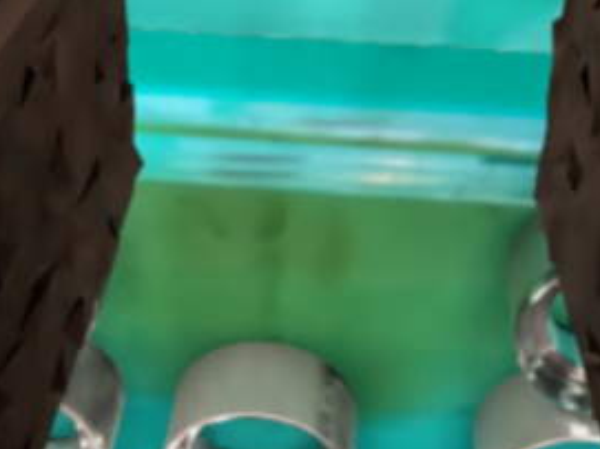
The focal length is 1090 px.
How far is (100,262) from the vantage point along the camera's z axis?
0.073m

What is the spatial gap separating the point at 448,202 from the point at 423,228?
0.014 metres

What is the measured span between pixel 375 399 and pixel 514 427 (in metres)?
0.058

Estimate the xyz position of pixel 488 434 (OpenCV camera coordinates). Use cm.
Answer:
(7.0, 7.9, 41.6)

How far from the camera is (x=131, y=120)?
82 mm

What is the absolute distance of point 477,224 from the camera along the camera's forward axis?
0.381 meters

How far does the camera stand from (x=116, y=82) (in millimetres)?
76

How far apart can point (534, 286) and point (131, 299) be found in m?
0.152

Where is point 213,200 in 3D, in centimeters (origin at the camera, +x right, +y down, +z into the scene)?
(-3.0, -0.9, 38.2)

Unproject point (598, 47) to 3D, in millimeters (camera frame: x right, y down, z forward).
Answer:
(19, -11, 68)

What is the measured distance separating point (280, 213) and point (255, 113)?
0.041 meters

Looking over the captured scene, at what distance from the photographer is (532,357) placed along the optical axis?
0.371m

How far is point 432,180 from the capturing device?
0.371 m

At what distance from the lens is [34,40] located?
54 millimetres

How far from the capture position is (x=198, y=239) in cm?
39.3

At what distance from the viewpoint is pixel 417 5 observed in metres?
0.195

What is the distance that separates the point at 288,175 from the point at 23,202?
320 mm
